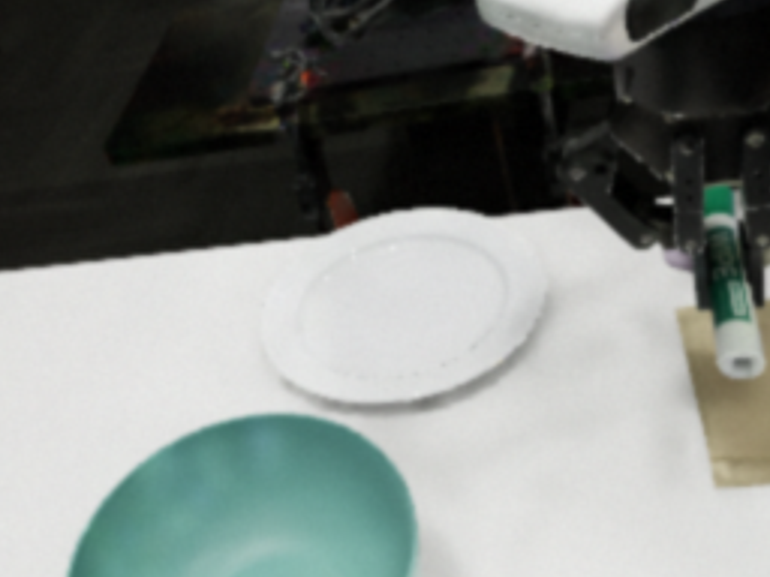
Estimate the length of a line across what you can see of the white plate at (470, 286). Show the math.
True span ≈ 18.5 cm
Opposite edges: (261, 341), (544, 270)
Apparent span = √((544 - 261)² + (341 - 270)²) = 292 px
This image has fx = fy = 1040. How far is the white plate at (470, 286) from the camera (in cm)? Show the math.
Distance = focal length · true span / apparent span = 1040 · 18.5 / 292 = 65.9 cm
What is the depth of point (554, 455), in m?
0.550
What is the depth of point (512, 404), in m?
0.588
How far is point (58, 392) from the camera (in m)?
0.722
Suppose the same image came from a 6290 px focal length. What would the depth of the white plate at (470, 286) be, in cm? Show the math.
Distance = focal length · true span / apparent span = 6290 · 18.5 / 292 = 398.5 cm
